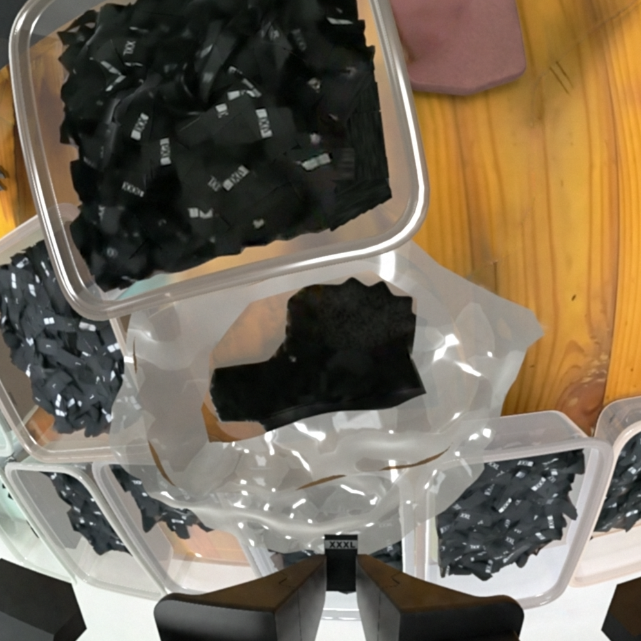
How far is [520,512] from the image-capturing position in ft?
0.77

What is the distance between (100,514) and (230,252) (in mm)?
317

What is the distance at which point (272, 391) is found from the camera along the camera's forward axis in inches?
9.08

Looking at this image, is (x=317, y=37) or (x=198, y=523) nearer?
(x=317, y=37)

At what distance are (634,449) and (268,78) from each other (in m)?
0.31

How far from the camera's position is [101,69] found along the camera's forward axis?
159 millimetres

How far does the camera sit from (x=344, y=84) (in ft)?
0.47

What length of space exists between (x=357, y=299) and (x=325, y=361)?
37mm

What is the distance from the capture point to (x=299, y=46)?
5.14 inches

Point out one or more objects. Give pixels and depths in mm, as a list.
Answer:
- clear tub [19,413]: 250 mm

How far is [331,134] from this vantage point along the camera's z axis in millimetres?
151

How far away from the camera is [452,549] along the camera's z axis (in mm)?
264

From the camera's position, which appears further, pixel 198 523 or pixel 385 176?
pixel 198 523

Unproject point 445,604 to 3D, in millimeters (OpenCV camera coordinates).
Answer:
(26, 60, 67)

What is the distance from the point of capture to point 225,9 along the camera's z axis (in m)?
0.14

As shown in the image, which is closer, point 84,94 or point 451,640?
point 451,640

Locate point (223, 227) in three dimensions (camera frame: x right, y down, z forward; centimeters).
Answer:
(-4.1, -4.0, 16.5)
